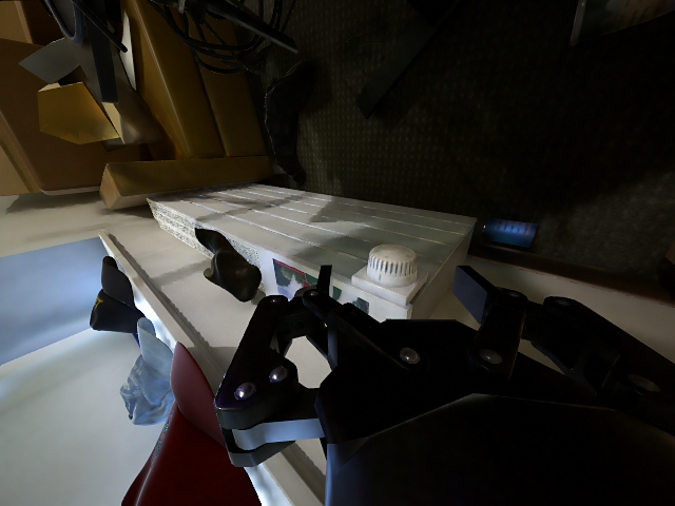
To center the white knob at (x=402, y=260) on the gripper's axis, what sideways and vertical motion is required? Aligning the claw with the white knob at (x=402, y=260) in the tool frame takes 0.034 m to the right and 0.029 m down.
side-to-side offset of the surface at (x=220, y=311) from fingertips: 0.285 m to the left to line up with the surface at (x=220, y=311).
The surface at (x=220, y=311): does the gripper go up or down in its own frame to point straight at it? To aim directly at the surface at (x=220, y=311), the end effector must shift, in its own frame, down.
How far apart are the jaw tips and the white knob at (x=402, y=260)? About 0.100 m.
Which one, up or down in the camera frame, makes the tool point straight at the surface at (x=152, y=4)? Nudge it up.
